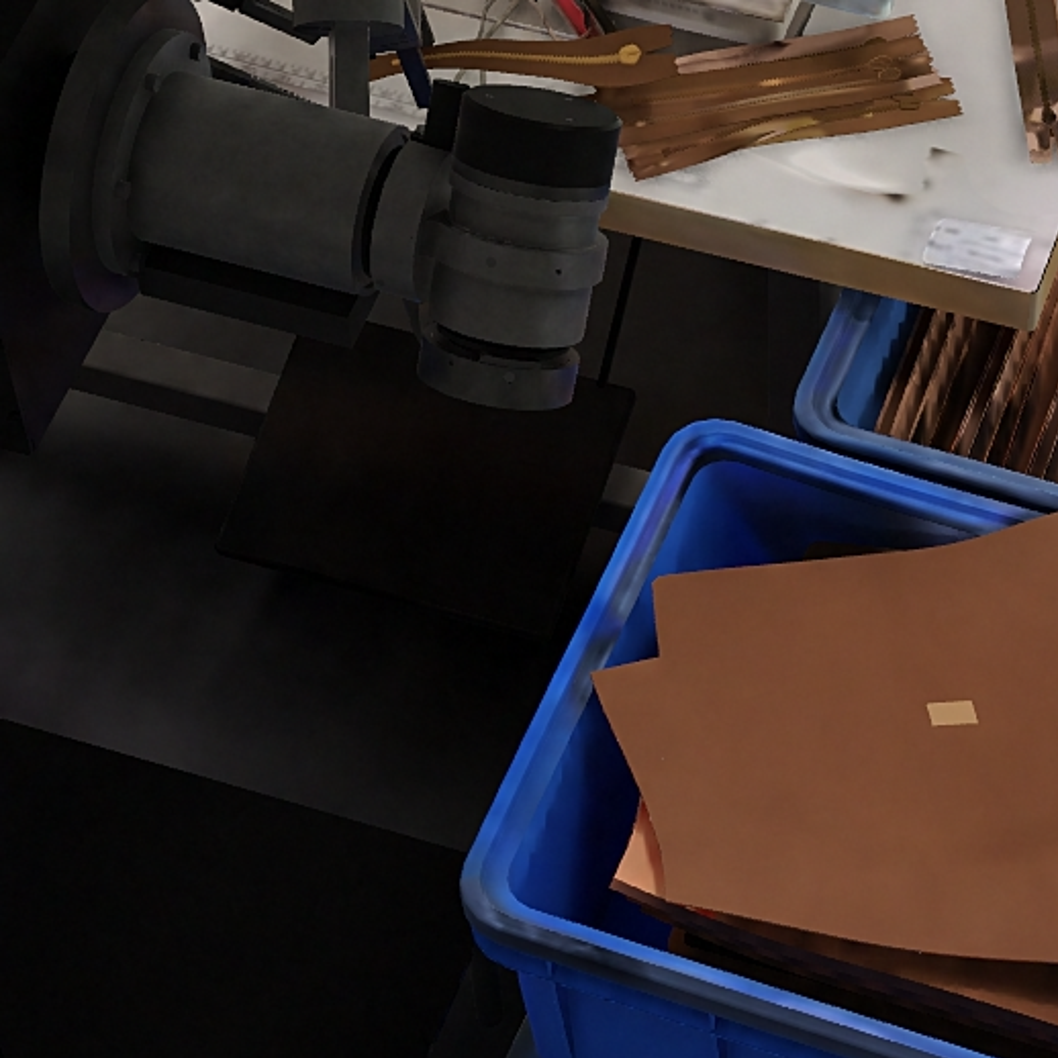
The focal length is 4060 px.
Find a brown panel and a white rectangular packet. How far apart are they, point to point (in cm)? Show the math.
Brown panel: at (883, 793), depth: about 231.3 cm
White rectangular packet: at (963, 244), depth: about 242.8 cm
Difference in the image plane: about 32.9 cm
Depth difference = 242.8 - 231.3 = 11.5 cm
Total distance = sqrt(difference in the image plane^2 + depth difference^2) = sqrt(32.9^2 + 11.5^2) = 34.9 cm
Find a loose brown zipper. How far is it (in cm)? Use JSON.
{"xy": [652, 125], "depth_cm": 249.3}
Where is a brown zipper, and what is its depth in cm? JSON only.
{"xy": [613, 54], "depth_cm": 245.8}
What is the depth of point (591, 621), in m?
2.365
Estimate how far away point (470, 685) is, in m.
3.196
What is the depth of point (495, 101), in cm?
184.6
